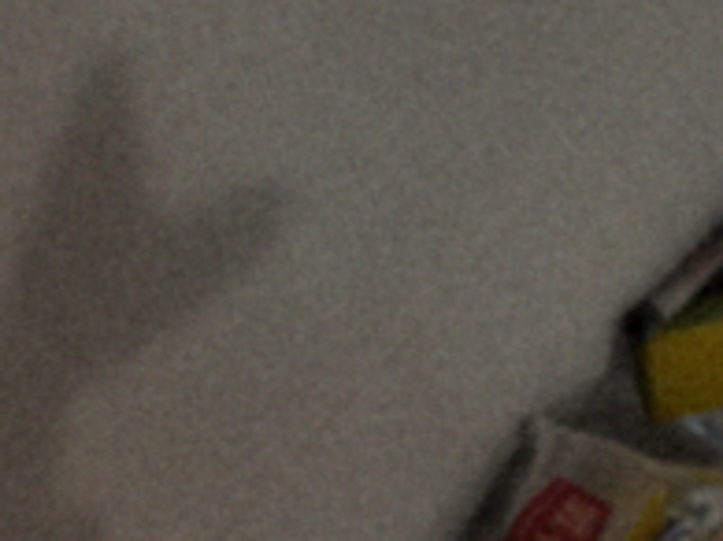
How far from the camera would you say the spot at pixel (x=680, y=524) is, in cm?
82.4 centimetres
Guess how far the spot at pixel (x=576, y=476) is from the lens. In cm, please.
80.8 centimetres
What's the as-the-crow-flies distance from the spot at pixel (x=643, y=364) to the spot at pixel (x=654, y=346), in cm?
1.5 centimetres
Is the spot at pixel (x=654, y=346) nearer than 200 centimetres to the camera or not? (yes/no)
yes
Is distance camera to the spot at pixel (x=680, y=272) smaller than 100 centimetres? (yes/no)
yes
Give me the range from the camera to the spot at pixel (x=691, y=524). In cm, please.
83.0 centimetres
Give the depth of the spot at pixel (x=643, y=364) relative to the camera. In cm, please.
84.7 centimetres
